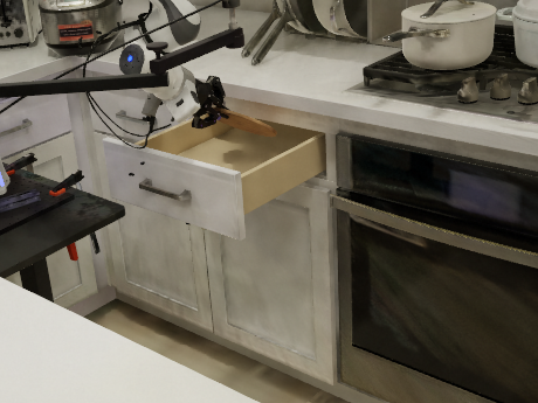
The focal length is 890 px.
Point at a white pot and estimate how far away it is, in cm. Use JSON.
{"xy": [462, 40], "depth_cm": 192.5}
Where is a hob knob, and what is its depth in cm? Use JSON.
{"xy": [469, 87], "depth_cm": 189.4}
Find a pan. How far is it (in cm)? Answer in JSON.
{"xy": [277, 13], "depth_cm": 250.9}
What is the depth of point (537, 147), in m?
1.710
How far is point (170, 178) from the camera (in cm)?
205.3
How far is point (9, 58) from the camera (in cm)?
268.1
